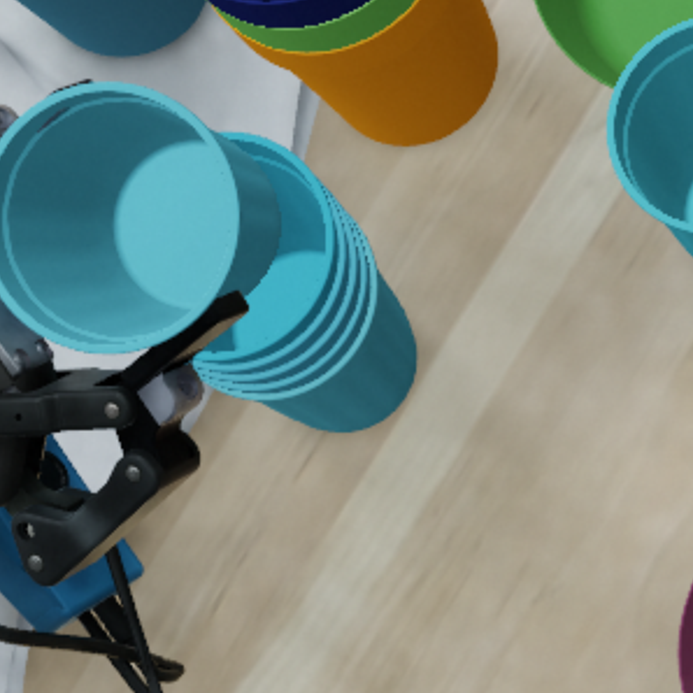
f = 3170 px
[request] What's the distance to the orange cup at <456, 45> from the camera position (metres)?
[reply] 1.117 meters.
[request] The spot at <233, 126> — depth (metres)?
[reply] 1.203 meters.
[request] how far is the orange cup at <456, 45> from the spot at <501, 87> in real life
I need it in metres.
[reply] 0.075 meters.
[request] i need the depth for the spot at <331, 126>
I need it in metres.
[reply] 1.201 meters.
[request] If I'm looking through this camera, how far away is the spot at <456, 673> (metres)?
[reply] 1.144 meters.
